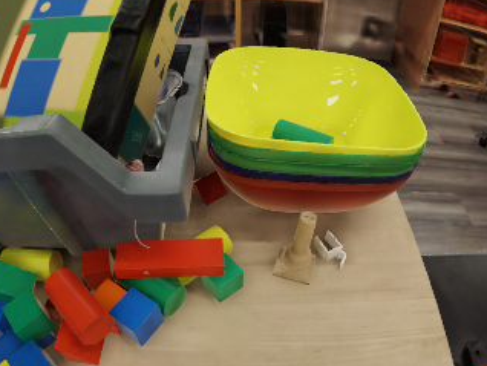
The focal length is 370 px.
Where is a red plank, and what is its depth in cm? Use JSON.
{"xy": [137, 258], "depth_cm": 28.8}
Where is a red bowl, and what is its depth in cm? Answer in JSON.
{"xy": [284, 198], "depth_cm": 30.6}
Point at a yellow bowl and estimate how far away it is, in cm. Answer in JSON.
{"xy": [307, 98], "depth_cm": 40.7}
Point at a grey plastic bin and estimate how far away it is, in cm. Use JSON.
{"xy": [57, 195], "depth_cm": 26.3}
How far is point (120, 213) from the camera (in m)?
0.24
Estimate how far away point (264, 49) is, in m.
0.38
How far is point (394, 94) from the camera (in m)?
0.34
